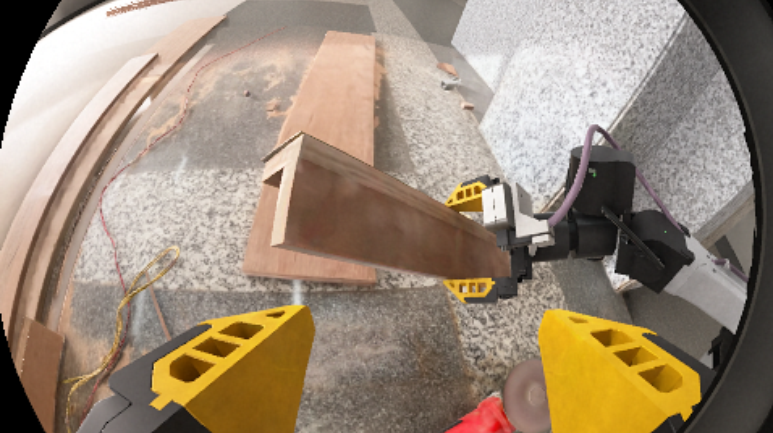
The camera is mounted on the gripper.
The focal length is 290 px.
Question: What is the forward (approach-axis) distance from the jaw tips to the red angle grinder located at (524, 386) (inches)?
Answer: about 6.5 inches

Question: Lining up with the red angle grinder located at (524, 386) — what's the left/right and up/down move for the gripper (inches)?
Answer: right by 6.4 inches, then down by 12.9 inches

Question: Based on the wrist camera, what up or down move of the end effector aligns it with the surface at (361, 425) (inches)?
Answer: down by 15.1 inches

Question: left or right of the jaws: the surface at (542, 407)
Answer: right

Question: What is the full left/right, up/down, forward/back move of the jaws toward the surface at (519, 391) (inches)?
Answer: right by 6.1 inches, then down by 12.9 inches, then forward by 6.2 inches

